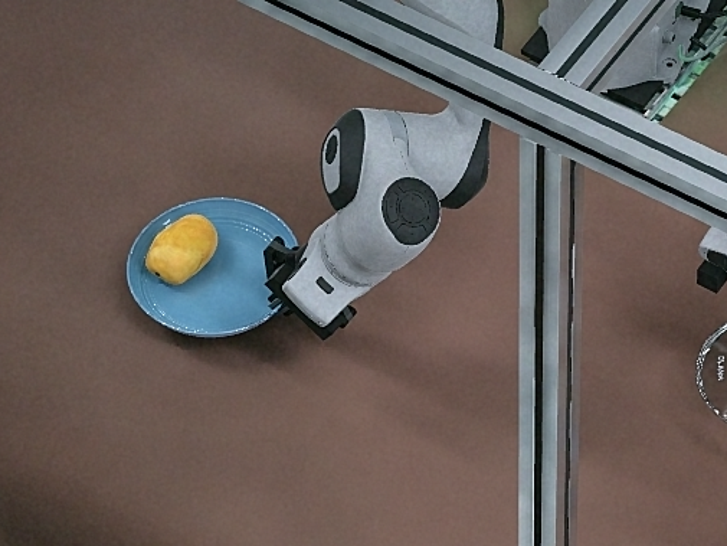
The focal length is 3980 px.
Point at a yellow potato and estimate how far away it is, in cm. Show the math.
Position in the image: (179, 258)
Endpoints: (156, 274), (209, 221)
Apparent size = sqrt((209 - 156)^2 + (274 - 221)^2) = 75 px
Real size: about 8.7 cm
Depth = focal length * real size / apparent size = 3980 * 8.7 / 75 = 461.7 cm
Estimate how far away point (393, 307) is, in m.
4.553
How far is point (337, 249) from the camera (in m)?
4.284
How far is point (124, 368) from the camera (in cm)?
449.8
